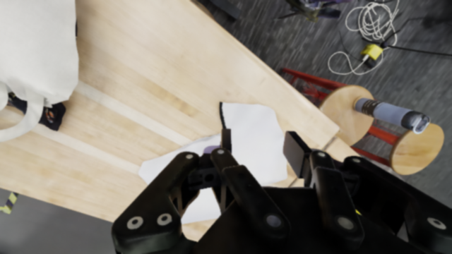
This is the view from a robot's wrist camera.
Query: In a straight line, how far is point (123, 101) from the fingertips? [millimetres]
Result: From the fingertips, the distance to point (123, 101) comes to 376 millimetres.
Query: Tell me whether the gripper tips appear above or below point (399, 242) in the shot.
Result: In the shot, the gripper tips are above point (399, 242).
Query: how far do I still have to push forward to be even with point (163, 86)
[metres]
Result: The gripper's remaining advance to be level with point (163, 86) is 0.292 metres.
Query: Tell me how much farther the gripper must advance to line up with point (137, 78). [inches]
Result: Only counting the approach direction, point (137, 78) is forward of the fingertip plane by 11.2 inches.
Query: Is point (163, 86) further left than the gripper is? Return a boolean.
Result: true
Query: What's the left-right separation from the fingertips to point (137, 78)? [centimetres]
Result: Measured sideways from the fingers, the position of point (137, 78) is 21.4 centimetres to the left.
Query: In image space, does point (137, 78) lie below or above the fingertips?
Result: In the picture, point (137, 78) is above the fingertips.
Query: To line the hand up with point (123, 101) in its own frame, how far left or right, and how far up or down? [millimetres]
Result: To center point (123, 101) on the tool axis, the gripper moves 251 millimetres to the left and 43 millimetres down.
